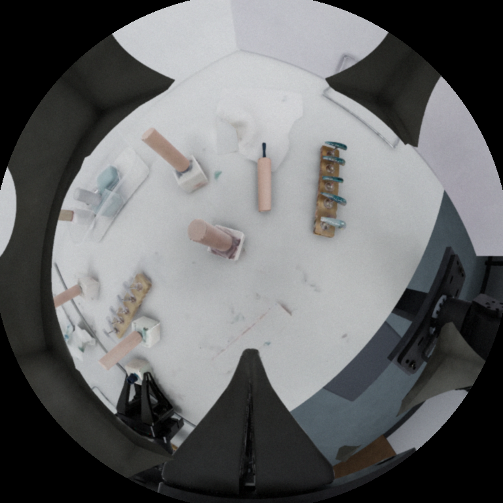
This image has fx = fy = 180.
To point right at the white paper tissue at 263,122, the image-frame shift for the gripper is up.
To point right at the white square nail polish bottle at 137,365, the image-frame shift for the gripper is down.
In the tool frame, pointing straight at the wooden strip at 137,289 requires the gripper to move down.
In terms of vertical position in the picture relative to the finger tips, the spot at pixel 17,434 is further down.
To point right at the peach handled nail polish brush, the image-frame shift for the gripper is up.
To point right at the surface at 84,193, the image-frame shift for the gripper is up.
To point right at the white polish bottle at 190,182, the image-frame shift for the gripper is up.
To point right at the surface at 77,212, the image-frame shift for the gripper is up.
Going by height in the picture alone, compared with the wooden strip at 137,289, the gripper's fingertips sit lower.
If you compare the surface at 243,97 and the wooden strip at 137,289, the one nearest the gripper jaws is the wooden strip at 137,289.
